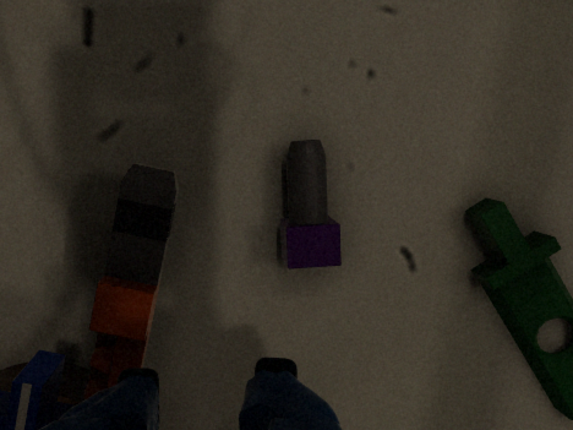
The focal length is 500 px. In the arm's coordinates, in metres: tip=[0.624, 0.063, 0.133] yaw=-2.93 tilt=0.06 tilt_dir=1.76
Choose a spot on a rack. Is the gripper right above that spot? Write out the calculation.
Rack: pixel (146, 202)
Going straight down, the gripper lands at: (214, 299)
Error right in the image: about -0.022 m
Error up in the image: about 0.047 m
Image right, in the arm's axes = (cos(yaw), sin(yaw)) = (cos(-2.93), sin(-2.93)) = (-0.978, -0.210)
Image up, in the arm's axes = (-sin(yaw), cos(yaw)) = (0.210, -0.978)
Move = error right * image right + error up * image up = -0.022 * (-0.978, -0.210) + 0.047 * (0.210, -0.978) = (0.031, -0.041) m
Goal = tip + move = (0.624, 0.063) + (0.031, -0.041) = (0.655, 0.022) m
Distance to move = sqrt(0.031^2 + (-0.041)^2) = 0.051 m
Lined up (within 0.02 m)? 0.051 >= 0.02, so no
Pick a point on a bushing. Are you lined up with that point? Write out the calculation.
Bushing: pixel (305, 195)
Going straight down, the gripper lands at: (214, 299)
Error right in the image: about 0.034 m
Error up in the image: about 0.047 m
Image right, in the arm's axes = (cos(yaw), sin(yaw)) = (cos(-2.93), sin(-2.93)) = (-0.978, -0.210)
Image up, in the arm's axes = (-sin(yaw), cos(yaw)) = (0.210, -0.978)
Move = error right * image right + error up * image up = 0.034 * (-0.978, -0.210) + 0.047 * (0.210, -0.978) = (-0.023, -0.053) m
Goal = tip + move = (0.624, 0.063) + (-0.023, -0.053) = (0.601, 0.010) m
Distance to move = sqrt((-0.023)^2 + (-0.053)^2) = 0.058 m
Lined up (within 0.02 m)? 0.058 >= 0.02, so no
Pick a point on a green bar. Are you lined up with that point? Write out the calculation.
Green bar: pixel (533, 290)
Going straight down, the gripper lands at: (214, 299)
Error right in the image: about 0.129 m
Error up in the image: about 0.006 m
Image right, in the arm's axes = (cos(yaw), sin(yaw)) = (cos(-2.93), sin(-2.93)) = (-0.978, -0.210)
Image up, in the arm's axes = (-sin(yaw), cos(yaw)) = (0.210, -0.978)
Move = error right * image right + error up * image up = 0.129 * (-0.978, -0.210) + 0.006 * (0.210, -0.978) = (-0.125, -0.033) m
Goal = tip + move = (0.624, 0.063) + (-0.125, -0.033) = (0.499, 0.030) m
Distance to move = sqrt((-0.125)^2 + (-0.033)^2) = 0.129 m
Lined up (within 0.02 m)? 0.129 >= 0.02, so no
